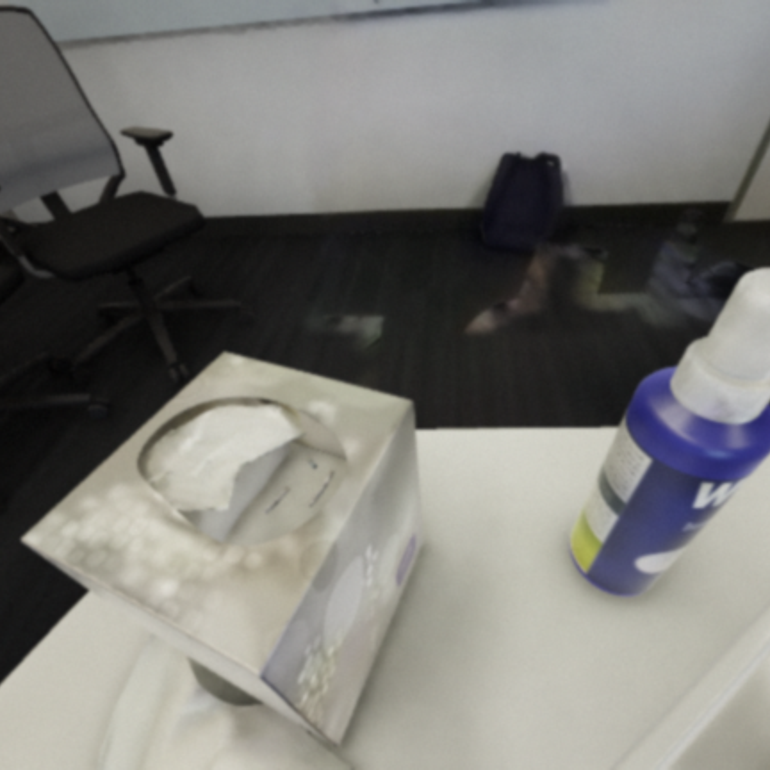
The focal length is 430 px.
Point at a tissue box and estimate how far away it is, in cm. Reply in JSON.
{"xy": [232, 571], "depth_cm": 14.0}
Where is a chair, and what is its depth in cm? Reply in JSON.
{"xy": [81, 241], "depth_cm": 130.0}
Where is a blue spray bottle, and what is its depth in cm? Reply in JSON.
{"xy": [690, 457], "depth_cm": 16.0}
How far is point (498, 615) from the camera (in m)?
0.246
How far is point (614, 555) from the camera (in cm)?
22.2
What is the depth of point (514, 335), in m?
1.615
